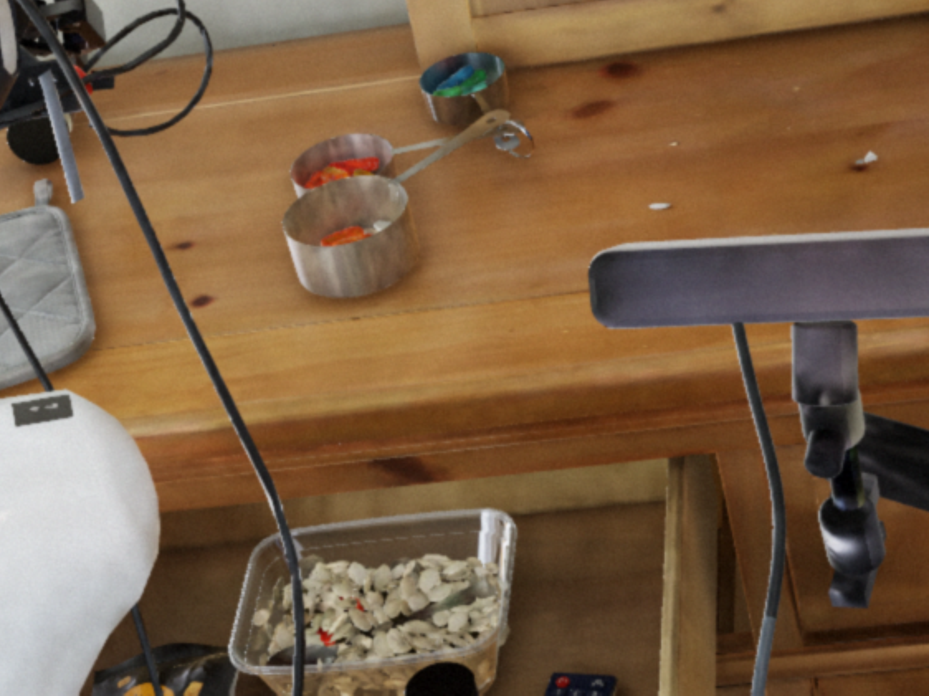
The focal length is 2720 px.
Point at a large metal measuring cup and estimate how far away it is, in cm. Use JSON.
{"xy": [372, 192], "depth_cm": 180.3}
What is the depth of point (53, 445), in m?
1.091
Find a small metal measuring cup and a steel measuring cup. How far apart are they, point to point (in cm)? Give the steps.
Small metal measuring cup: pixel (457, 111), depth ~ 190.3 cm
Steel measuring cup: pixel (361, 149), depth ~ 187.4 cm
Offset across the image ~ 7.2 cm
Depth offset = 190.3 - 187.4 = 2.9 cm
Total distance = sqrt(offset across the image**2 + depth offset**2) = sqrt(7.2**2 + 2.9**2) = 7.8 cm
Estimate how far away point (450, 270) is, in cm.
175.6
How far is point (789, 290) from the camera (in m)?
0.982
